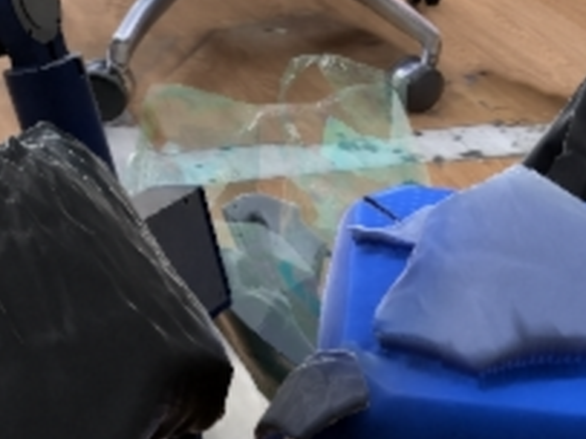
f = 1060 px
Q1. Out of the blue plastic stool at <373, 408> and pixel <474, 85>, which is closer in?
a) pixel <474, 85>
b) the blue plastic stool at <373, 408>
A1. b

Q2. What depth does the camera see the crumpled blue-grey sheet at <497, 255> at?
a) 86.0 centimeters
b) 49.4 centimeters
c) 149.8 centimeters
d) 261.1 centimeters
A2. b

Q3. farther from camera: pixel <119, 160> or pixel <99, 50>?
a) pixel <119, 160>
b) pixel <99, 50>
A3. b

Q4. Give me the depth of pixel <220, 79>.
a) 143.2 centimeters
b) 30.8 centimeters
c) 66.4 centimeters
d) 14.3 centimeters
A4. a

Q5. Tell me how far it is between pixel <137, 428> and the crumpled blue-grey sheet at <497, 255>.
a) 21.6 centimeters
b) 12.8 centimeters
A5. a

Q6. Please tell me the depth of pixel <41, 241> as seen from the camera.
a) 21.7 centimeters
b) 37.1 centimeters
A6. b

